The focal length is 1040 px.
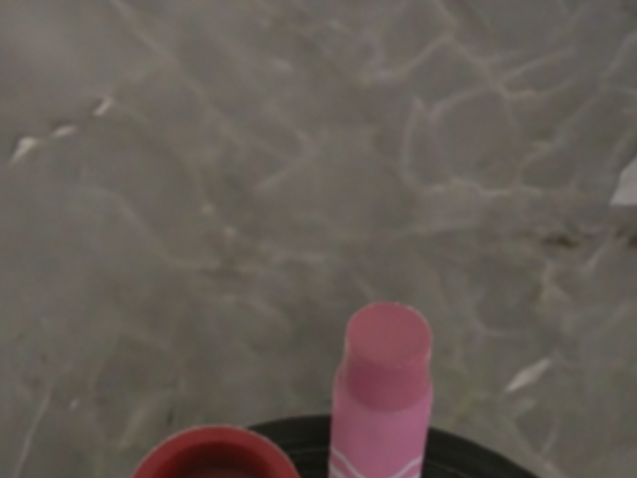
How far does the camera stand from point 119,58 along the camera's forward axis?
0.253 metres

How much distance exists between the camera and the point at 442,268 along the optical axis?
0.795 ft

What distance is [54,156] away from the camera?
24.6 centimetres

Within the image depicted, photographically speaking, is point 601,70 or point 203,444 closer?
point 203,444

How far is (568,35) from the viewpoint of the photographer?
26.0 centimetres

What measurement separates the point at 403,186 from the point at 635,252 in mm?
57

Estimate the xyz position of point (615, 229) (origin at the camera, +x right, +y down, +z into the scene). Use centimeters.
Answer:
(7.0, -0.2, 24.7)

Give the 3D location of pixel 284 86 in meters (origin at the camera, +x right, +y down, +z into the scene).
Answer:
(-0.008, -0.037, 0.253)

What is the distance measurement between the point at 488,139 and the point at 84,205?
0.098 m

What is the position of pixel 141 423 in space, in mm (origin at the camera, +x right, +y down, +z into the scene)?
(-39, 41, 230)

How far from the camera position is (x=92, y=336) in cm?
23.4

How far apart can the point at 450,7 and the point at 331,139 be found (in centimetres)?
4.7

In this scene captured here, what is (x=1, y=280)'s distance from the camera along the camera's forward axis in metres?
0.237

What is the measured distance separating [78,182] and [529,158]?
10.8 centimetres

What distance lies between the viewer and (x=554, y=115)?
0.254m

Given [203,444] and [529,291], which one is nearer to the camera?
[203,444]

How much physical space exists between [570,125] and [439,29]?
4.0 centimetres

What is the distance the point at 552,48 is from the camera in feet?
0.851

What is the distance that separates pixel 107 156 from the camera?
0.808 ft

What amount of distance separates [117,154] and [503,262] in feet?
0.311
